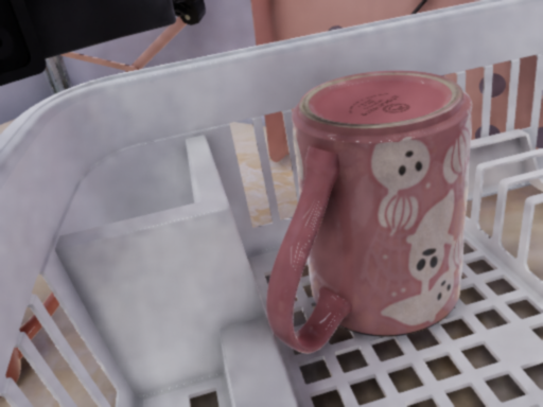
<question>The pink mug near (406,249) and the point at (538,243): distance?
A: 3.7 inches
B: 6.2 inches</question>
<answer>B</answer>
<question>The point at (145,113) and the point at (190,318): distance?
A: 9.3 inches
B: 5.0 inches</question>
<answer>B</answer>
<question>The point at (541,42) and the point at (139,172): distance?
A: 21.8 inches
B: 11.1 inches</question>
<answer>B</answer>
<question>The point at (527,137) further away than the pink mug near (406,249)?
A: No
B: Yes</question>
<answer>B</answer>
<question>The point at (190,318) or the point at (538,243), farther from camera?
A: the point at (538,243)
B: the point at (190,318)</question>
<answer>A</answer>
